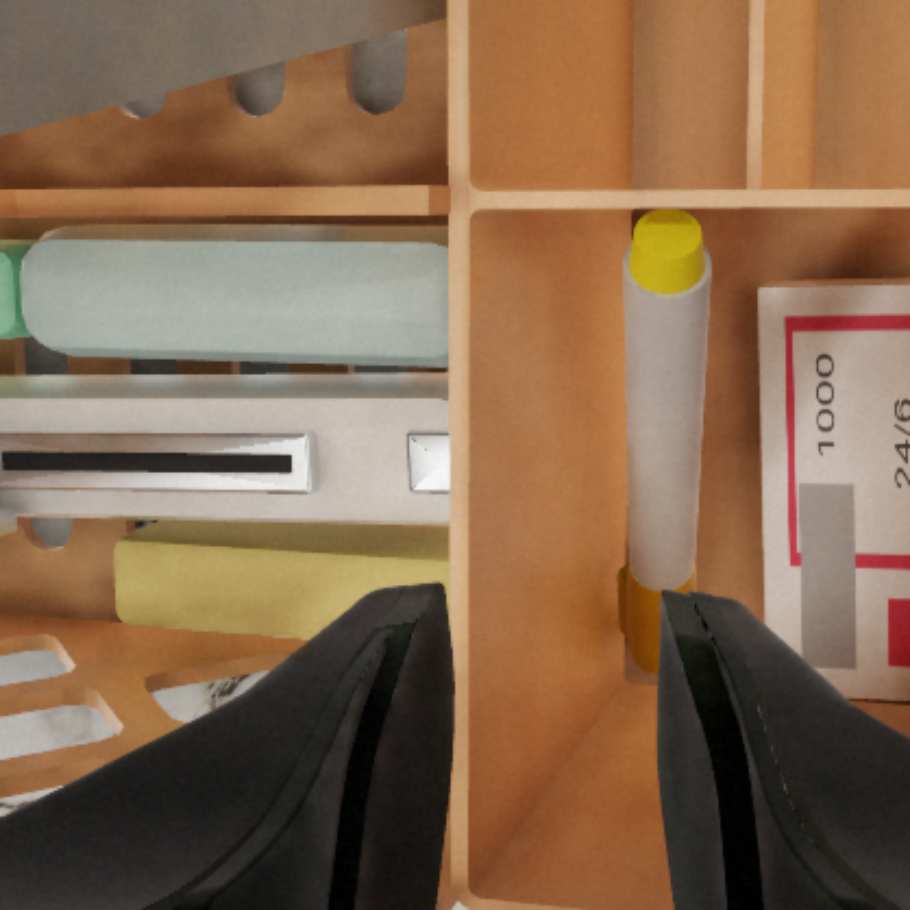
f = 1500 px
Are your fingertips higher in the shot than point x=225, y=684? Yes
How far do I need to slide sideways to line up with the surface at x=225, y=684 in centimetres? Left: 6.6 centimetres
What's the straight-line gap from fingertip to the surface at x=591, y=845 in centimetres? 7.1 centimetres
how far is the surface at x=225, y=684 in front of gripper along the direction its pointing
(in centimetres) 8.0 centimetres
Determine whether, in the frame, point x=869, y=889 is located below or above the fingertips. Below
